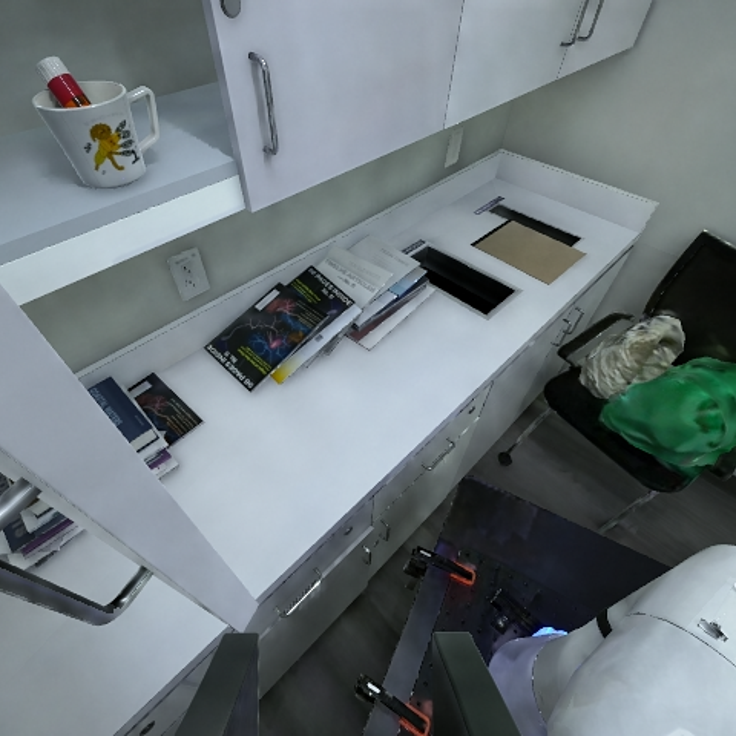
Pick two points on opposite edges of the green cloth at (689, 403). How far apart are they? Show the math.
Real span: about 28.8 cm
Endpoints: (676, 366), (712, 464)
Span in the image = sqrt((712 - 676)^2 + (464 - 366)^2) = 104 px
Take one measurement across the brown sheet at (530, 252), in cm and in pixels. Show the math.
Real span: about 29.2 cm
Endpoints: (487, 233), (568, 269)
Span in the image = sqrt((568 - 487)^2 + (269 - 233)^2) = 89 px
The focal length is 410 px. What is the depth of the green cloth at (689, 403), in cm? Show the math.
Distance = focal length * real span / span in the image = 410 * 28.8 / 104 = 113.5 cm
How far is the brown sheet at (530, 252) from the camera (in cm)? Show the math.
Distance = focal length * real span / span in the image = 410 * 29.2 / 89 = 134.5 cm
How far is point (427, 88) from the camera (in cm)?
69.8
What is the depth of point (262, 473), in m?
0.846
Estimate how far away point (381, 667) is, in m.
1.331
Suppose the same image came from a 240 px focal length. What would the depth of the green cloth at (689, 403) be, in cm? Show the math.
Distance = focal length * real span / span in the image = 240 * 28.8 / 104 = 66.5 cm
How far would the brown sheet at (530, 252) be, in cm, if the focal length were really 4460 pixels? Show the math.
Distance = focal length * real span / span in the image = 4460 * 29.2 / 89 = 1463.3 cm
